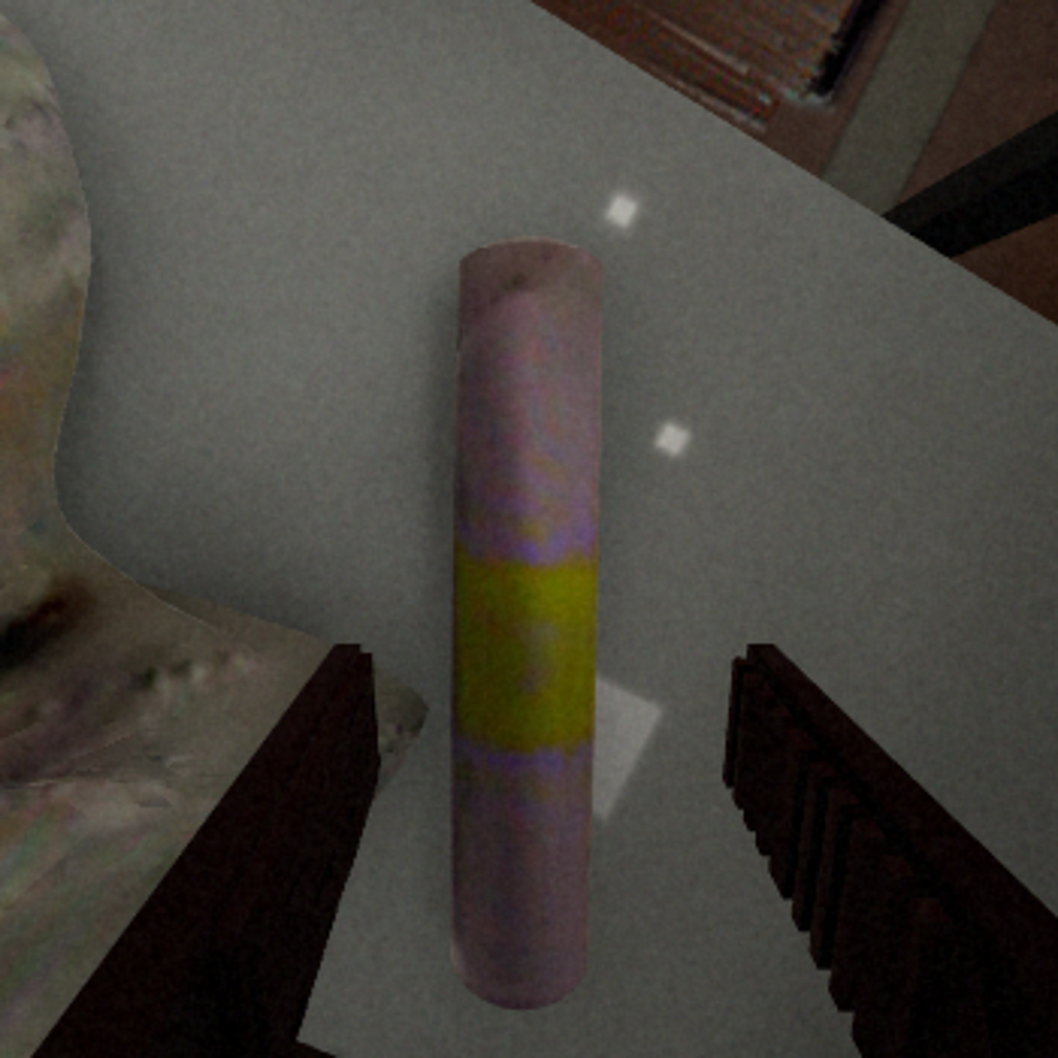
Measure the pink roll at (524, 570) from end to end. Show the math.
True span ≈ 15.0 cm
Opposite edges: (517, 1009), (530, 236)
Span in the image = √((530 - 517)² + (1009 - 236)²) = 773 px
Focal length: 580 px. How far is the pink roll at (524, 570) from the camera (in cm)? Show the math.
Depth = focal length × true span / span in the image = 580 × 15.0 / 773 = 11.3 cm
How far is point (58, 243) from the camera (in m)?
0.11
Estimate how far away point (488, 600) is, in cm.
11.4
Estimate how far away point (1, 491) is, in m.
0.10
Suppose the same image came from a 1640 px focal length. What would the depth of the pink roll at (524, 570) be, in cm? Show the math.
Depth = focal length × true span / span in the image = 1640 × 15.0 / 773 = 31.8 cm
